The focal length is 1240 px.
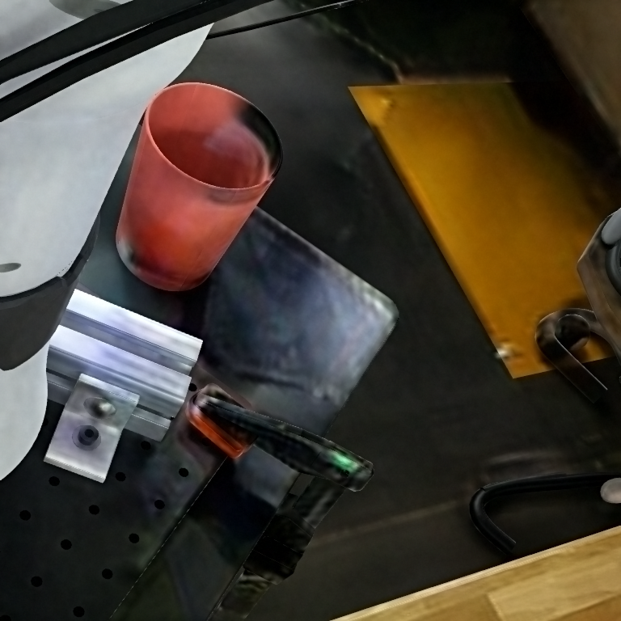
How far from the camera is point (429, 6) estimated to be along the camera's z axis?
247.1 centimetres

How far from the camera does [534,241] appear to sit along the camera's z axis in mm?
2170

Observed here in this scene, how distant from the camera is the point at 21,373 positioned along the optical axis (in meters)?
0.522

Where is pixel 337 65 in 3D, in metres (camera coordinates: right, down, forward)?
(0.049, -0.442, 2.239)

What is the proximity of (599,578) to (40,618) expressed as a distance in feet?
1.179

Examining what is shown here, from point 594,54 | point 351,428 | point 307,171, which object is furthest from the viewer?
point 594,54

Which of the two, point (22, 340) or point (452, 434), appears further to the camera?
point (452, 434)

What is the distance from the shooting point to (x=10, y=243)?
431 millimetres

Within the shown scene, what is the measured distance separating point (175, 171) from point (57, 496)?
0.188 m

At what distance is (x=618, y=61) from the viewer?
2399 millimetres

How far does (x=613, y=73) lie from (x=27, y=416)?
2.046 meters

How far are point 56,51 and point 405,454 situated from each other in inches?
61.39

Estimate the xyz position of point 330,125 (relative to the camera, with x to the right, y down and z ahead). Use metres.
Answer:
(0.034, -0.317, 2.132)

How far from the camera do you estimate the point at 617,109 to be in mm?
2415

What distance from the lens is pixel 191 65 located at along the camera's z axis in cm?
207.9

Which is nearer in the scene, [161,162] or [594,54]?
[161,162]

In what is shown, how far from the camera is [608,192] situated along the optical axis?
92.23 inches
